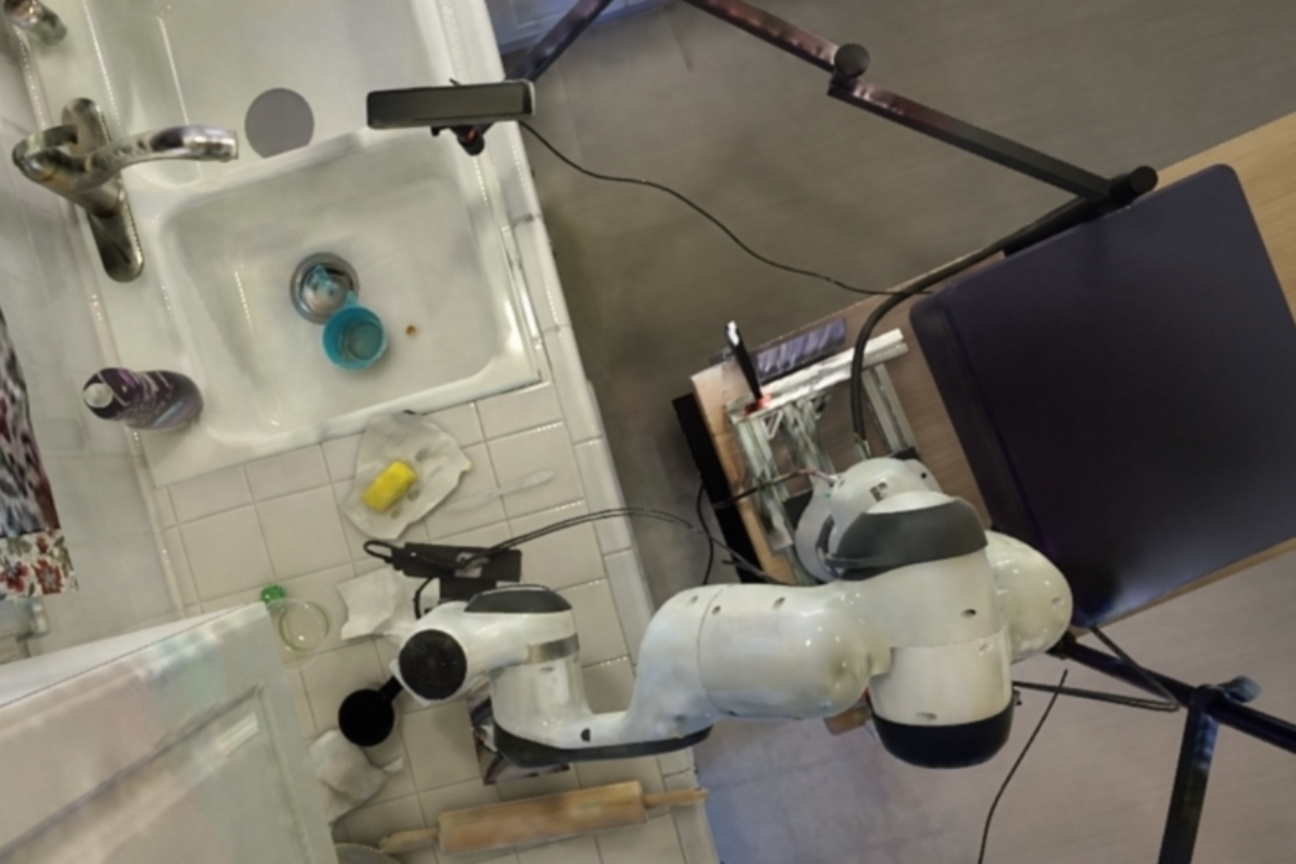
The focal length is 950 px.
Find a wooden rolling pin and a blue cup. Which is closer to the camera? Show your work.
Wooden rolling pin: pixel (485, 832), depth ≈ 125.5 cm
Blue cup: pixel (353, 344), depth ≈ 149.5 cm
Comparison: 125.5 < 149.5
Closer: wooden rolling pin
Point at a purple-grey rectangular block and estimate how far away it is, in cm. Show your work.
Position in the image: (807, 349)
Edges: (758, 368), (846, 330)
Span in pixels = √((846 − 758)² + (368 − 330)²) = 96 px
True span ≈ 13.7 cm
Depth = focal length × true span / span in pixels = 950 × 13.7 / 96 = 135.6 cm
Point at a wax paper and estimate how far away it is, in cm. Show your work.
Position in the image: (407, 426)
Edges: (347, 516), (437, 426)
Span in pixels = √((437 − 347)² + (516 − 426)²) = 127 px
True span ≈ 17.4 cm
Depth = focal length × true span / span in pixels = 950 × 17.4 / 127 = 130.2 cm
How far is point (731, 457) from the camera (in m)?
1.448
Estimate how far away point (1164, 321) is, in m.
1.206
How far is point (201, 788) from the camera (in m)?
0.629
